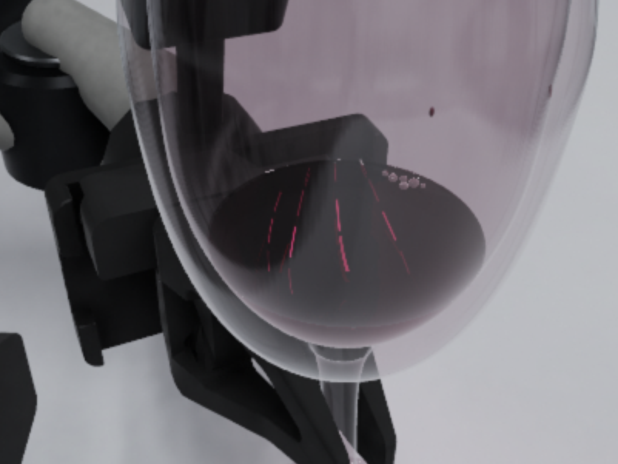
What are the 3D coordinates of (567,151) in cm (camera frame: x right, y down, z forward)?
(18.6, -5.8, 57.3)

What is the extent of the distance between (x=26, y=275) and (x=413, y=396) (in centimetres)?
22.8

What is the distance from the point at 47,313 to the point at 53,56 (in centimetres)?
18.5

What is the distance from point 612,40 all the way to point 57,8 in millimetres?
589

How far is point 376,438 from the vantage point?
0.636 ft

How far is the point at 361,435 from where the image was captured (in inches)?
8.02

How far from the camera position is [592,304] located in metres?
0.438

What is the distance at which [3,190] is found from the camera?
53.5cm

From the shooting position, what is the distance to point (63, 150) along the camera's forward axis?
11.98 inches

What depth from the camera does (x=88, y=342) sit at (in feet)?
0.827

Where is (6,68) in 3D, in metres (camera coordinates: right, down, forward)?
(-0.106, -0.057, 0.293)

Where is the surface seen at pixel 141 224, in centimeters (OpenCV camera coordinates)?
(-4.4, -0.2, 21.7)

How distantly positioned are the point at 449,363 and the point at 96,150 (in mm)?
201

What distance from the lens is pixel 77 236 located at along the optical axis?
228mm

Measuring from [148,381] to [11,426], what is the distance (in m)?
0.289

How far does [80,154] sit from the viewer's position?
307 mm

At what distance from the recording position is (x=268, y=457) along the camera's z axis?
14.11 inches

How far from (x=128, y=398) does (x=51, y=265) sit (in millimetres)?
118
